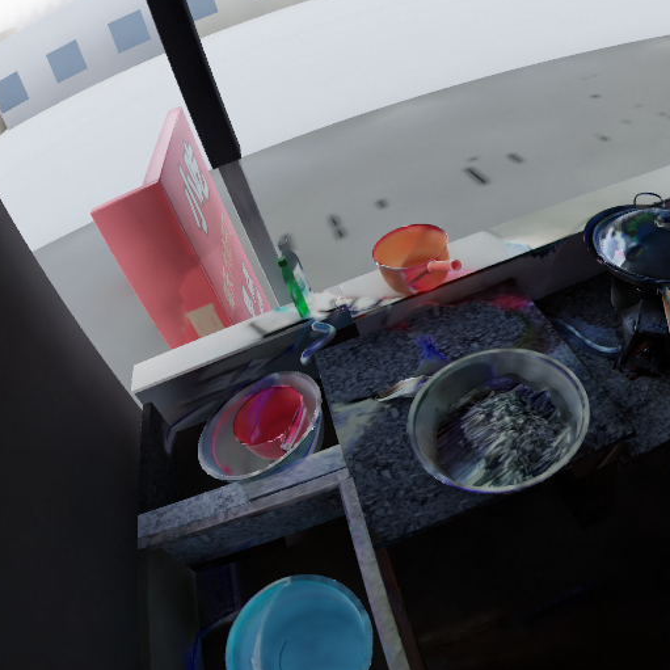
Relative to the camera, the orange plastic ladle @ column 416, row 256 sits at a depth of 60.4 inches.
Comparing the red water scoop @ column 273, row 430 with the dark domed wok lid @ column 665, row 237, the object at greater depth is the red water scoop.
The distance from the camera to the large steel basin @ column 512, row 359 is 45.0 inches.
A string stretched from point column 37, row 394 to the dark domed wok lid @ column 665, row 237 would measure 56.4 inches.
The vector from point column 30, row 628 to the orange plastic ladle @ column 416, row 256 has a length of 50.1 inches.
